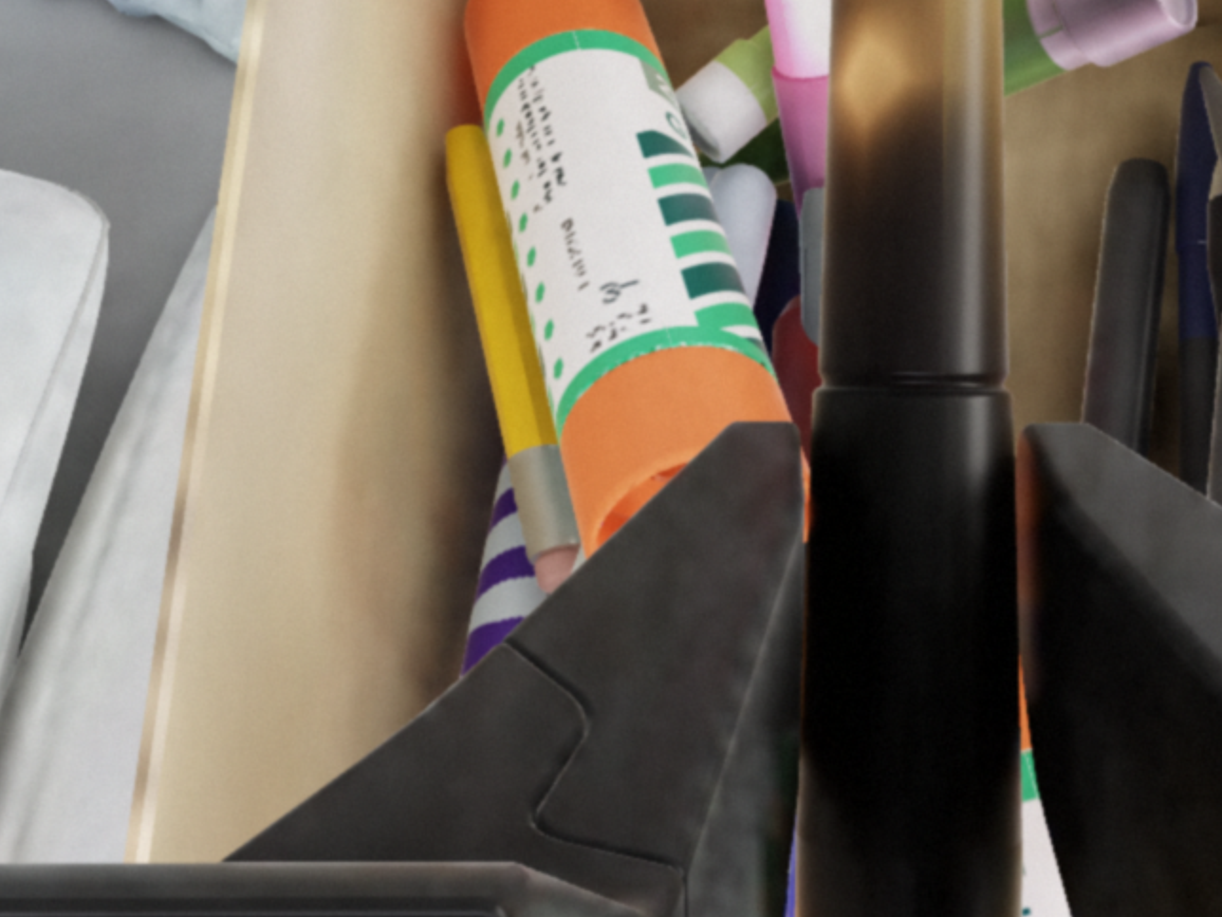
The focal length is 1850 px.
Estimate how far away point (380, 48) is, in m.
0.24
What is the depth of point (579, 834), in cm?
6.1
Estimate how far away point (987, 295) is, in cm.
10.3
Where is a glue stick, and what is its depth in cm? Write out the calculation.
Location: (575, 56)
Edges: (516, 261), (717, 214)
Size in the image = √((717 - 516)² + (261 - 214)²) = 206 px
Physical size ≈ 2.5 cm
Distance = focal length × physical size / size in the image = 1850 × 2.5 / 206 = 22.5 cm
